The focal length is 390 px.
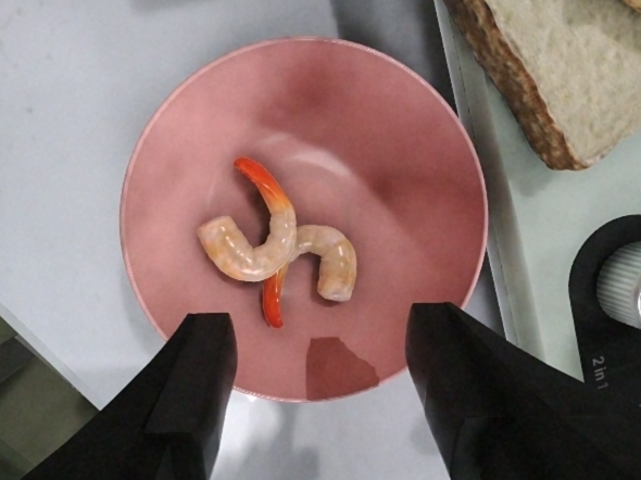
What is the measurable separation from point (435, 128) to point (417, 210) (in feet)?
0.134

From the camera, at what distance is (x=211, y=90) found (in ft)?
0.463

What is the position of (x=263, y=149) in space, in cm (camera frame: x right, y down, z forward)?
(-2.6, -4.1, 18.0)

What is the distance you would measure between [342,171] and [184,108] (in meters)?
0.078

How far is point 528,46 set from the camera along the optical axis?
0.392ft

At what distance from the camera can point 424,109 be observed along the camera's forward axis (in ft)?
0.483

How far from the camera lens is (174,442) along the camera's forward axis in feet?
0.257

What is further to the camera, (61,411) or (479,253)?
(61,411)

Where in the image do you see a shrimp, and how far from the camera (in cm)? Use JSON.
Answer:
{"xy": [276, 254], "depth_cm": 17.1}

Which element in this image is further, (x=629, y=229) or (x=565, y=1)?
(x=629, y=229)

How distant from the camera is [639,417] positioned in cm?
6.3

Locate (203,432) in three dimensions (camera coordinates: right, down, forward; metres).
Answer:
(-0.024, 0.040, 0.081)

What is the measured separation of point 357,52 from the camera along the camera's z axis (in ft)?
0.439

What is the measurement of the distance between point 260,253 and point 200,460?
0.099 metres

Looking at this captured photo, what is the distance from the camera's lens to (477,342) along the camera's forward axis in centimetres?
9.1

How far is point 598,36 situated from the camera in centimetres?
12.3

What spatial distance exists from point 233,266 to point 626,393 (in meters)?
0.176
